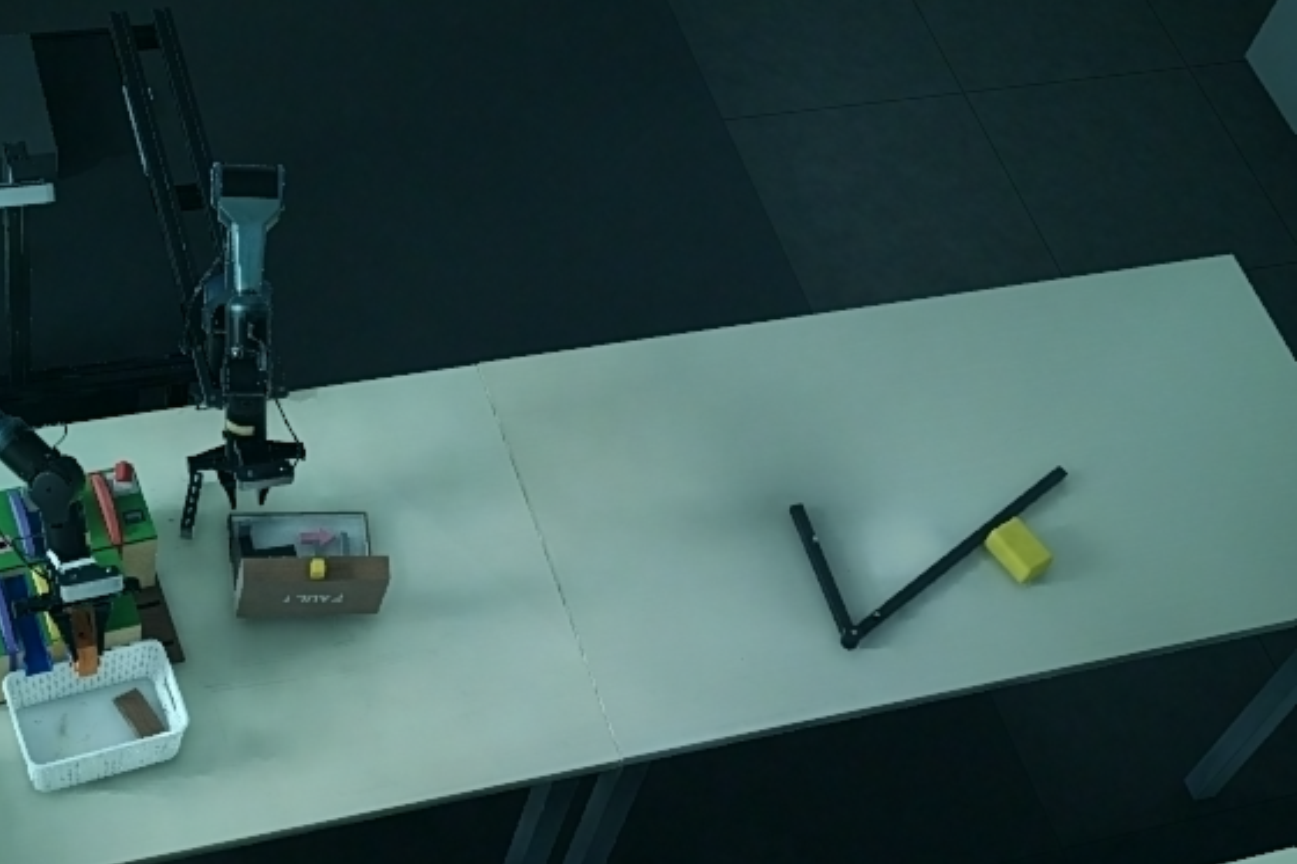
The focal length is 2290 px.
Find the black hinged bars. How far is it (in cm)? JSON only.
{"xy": [869, 624], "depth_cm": 338.4}
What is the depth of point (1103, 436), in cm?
369.5
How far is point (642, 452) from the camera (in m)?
3.51
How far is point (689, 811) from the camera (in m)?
4.03
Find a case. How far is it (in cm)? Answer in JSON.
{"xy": [364, 584], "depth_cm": 313.7}
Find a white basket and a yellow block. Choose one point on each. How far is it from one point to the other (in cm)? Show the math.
White basket: at (66, 747), depth: about 305.7 cm
Yellow block: at (1027, 547), depth: about 348.8 cm
Difference across the image: about 139.4 cm
Depth difference = 348.8 - 305.7 = 43.1 cm
Total distance = sqrt(difference across the image^2 + depth difference^2) = sqrt(139.4^2 + 43.1^2) = 145.9 cm
